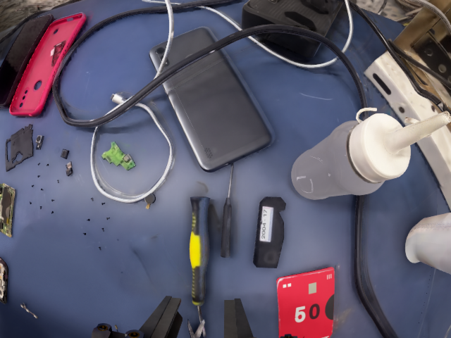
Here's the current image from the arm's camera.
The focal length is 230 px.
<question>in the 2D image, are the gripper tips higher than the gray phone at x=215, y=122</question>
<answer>No.</answer>
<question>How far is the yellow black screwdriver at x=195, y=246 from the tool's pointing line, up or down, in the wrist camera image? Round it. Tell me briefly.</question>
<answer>You need 0.05 metres up.</answer>
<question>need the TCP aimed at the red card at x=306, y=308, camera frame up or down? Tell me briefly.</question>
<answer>Move down in the image.</answer>
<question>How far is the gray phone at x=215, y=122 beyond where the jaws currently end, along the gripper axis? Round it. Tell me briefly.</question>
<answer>Close to 0.04 metres.</answer>
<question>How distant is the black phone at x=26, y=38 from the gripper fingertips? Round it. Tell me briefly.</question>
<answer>Roughly 0.44 metres.</answer>
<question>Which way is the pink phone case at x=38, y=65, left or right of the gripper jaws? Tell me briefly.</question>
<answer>The answer is left.</answer>
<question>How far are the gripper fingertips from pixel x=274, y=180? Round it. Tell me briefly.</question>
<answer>0.13 metres away.</answer>
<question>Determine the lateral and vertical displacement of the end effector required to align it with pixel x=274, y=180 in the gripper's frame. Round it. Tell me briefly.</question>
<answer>You'd move 0.06 metres right and 0.10 metres up.</answer>
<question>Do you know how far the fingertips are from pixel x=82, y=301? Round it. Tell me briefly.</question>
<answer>0.14 metres.</answer>
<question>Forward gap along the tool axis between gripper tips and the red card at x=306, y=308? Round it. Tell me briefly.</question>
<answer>Approximately 0.03 metres.</answer>
